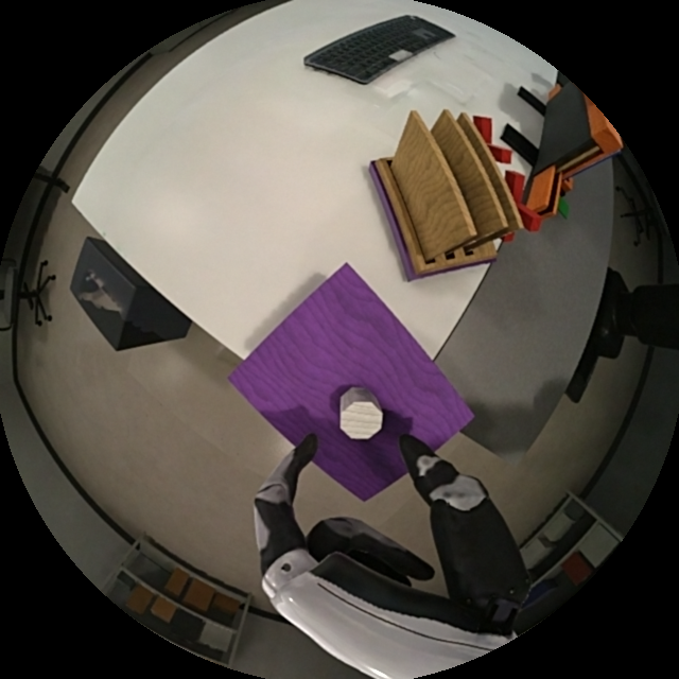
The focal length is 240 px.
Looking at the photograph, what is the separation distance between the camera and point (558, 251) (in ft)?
0.77

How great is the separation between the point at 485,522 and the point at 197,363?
4.002 ft

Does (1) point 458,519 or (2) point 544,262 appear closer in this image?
(1) point 458,519

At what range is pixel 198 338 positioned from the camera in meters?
1.01

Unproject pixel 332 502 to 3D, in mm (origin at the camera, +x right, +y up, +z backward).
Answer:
(-38, -899, -1110)

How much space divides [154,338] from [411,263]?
0.97m

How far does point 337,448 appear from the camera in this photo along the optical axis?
0.493ft

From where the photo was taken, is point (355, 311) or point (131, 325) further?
point (131, 325)

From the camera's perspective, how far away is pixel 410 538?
3.797 feet

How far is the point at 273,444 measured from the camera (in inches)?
42.04

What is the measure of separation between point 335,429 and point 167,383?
1.29 m

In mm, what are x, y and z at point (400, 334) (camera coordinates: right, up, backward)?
(37, 3, -142)

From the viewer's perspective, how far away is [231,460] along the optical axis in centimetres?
108.4

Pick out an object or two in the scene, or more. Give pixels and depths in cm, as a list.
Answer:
- purple box (381, 381): 14.5 cm
- keyboard (366, 71): 19.3 cm
- slotted block (415, 264): 21.2 cm

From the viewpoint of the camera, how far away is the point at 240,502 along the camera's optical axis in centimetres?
112.0

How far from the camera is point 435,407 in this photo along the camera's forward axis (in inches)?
5.79

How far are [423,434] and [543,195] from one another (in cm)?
31.8

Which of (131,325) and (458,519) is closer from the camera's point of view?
(458,519)
